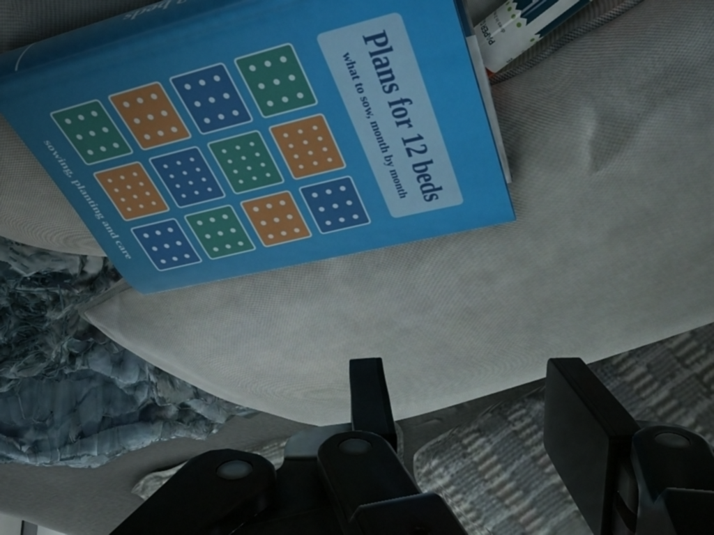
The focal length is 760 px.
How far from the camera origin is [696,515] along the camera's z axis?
94 millimetres

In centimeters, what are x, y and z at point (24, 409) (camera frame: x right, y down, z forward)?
(-35.3, 15.1, 81.2)

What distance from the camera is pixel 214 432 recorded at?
3.796 ft

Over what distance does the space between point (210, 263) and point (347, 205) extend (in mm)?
94

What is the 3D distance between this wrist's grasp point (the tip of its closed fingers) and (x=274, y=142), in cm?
24.9

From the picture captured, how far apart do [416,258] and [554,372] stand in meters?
0.336

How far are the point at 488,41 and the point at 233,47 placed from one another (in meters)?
0.139

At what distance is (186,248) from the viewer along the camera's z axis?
44.3 centimetres

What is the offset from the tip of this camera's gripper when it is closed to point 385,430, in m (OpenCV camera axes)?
(-0.018, -0.002, -0.038)

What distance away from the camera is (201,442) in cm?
119.8

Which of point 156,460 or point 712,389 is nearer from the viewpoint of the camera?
point 712,389

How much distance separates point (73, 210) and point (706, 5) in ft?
1.244

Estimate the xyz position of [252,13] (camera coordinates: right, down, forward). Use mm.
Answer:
(-46, -113, 340)

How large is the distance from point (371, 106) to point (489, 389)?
33.1cm

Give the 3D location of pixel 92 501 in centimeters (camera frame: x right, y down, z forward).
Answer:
(-44.9, 39.8, 129.8)

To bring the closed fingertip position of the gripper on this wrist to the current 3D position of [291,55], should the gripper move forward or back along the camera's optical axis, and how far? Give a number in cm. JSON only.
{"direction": "forward", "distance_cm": 18.6}

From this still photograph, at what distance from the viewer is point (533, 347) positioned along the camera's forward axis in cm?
53.5

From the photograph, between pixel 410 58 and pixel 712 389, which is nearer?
pixel 410 58

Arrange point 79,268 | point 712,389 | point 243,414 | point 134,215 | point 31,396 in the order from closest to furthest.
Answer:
1. point 134,215
2. point 79,268
3. point 31,396
4. point 712,389
5. point 243,414

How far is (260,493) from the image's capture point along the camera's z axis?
10.8 centimetres

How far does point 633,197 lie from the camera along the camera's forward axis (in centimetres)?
40.9

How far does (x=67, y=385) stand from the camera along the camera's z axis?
950 mm

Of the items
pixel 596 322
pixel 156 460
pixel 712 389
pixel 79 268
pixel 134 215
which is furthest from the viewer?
pixel 156 460

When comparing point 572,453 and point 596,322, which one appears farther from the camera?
point 596,322

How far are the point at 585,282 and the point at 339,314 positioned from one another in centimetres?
16.7

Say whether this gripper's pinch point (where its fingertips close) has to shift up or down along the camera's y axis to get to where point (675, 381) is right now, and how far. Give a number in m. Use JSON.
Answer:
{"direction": "down", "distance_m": 0.107}

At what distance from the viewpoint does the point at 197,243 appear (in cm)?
44.0
